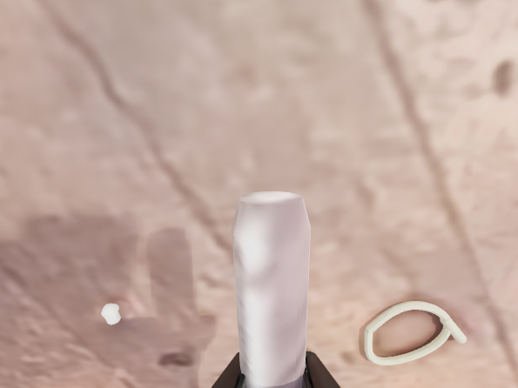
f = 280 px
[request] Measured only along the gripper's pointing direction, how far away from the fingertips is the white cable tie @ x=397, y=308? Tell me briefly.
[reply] 55 mm along the approach axis.
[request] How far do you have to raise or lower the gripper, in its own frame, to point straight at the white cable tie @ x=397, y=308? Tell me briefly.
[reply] You'd move 15 mm down.
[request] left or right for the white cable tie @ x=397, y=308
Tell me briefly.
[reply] I'd say right.
